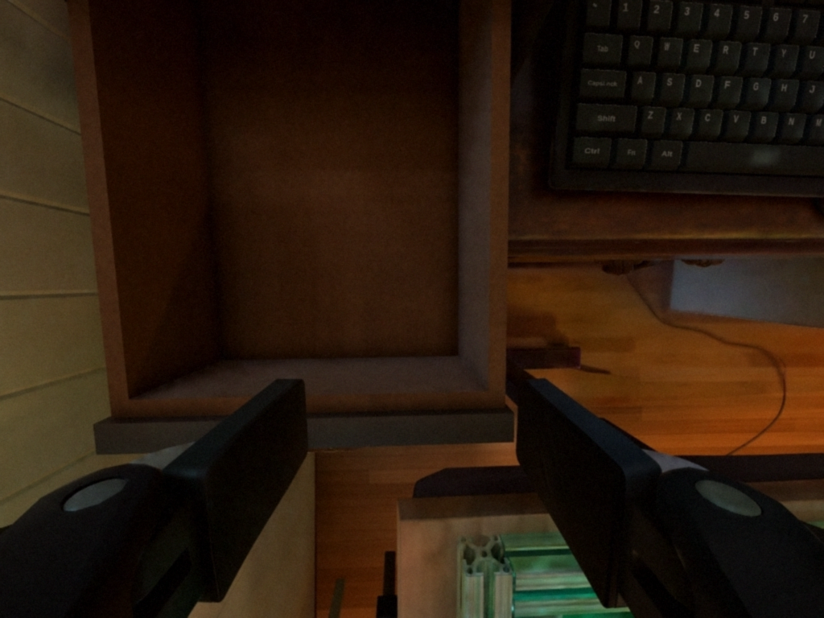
**Question:** I need the approach-axis distance from the fingertips to point (x=180, y=51). Measure in m. Number only.
**Answer:** 0.104

**Question:** how do i move the hand so it points straight at point (x=298, y=7), left/right and up/down
Measure in m.
**Answer:** 0.069 to the left, then 0.198 up

**Question:** How big a vertical shift, in the gripper frame, aims the gripper at point (x=180, y=51)? Measure in m.
**Answer:** 0.160 up

**Question:** How big is the gap between the gripper tips and point (x=789, y=49)? Measure in m. Number only.
**Answer:** 0.320

**Question:** Identify whether point (x=180, y=51) is left or right of the gripper in the image.
**Answer:** left

